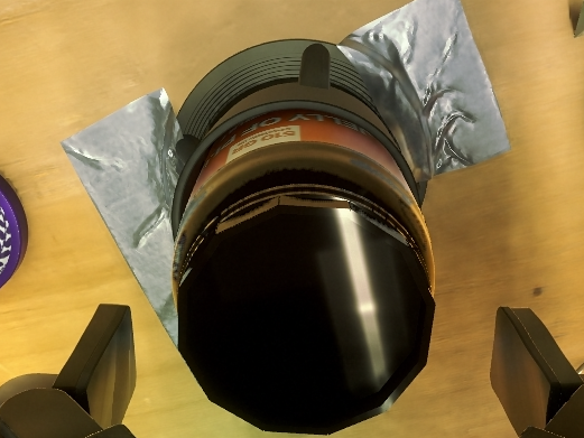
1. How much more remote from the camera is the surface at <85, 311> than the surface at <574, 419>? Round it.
Approx. 19 cm.
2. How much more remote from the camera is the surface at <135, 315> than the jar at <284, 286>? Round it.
Approx. 15 cm.
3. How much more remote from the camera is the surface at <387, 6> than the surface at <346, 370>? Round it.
Approx. 9 cm.
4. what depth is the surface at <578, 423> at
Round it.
Approx. 12 cm.
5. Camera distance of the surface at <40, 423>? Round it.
Approx. 12 cm.
